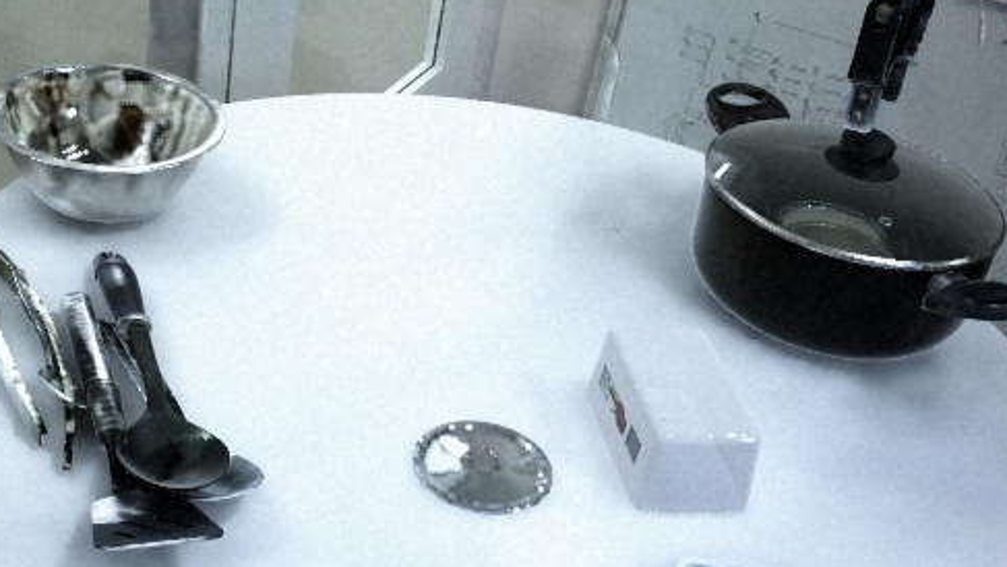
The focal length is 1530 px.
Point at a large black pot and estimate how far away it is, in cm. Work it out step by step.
Pixel: (757, 257)
Endpoints: (690, 243), (965, 319)
Size in the image = sqrt((965 - 690)**2 + (319 - 243)**2) = 285 px
Actual size ~ 22.6 cm
Depth = focal length * actual size / size in the image = 1530 * 22.6 / 285 = 121.3 cm
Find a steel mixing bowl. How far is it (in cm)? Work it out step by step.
Pixel: (92, 127)
Endpoints: (0, 141), (218, 141)
Size in the image = 218 - 0 = 218 px
Actual size ~ 17.5 cm
Depth = focal length * actual size / size in the image = 1530 * 17.5 / 218 = 122.8 cm
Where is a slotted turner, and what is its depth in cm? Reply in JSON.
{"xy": [137, 514], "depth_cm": 94.9}
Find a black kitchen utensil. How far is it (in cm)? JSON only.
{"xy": [154, 427], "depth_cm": 104.2}
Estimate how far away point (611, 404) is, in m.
1.11
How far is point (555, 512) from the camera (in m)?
1.04
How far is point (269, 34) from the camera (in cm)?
193.4
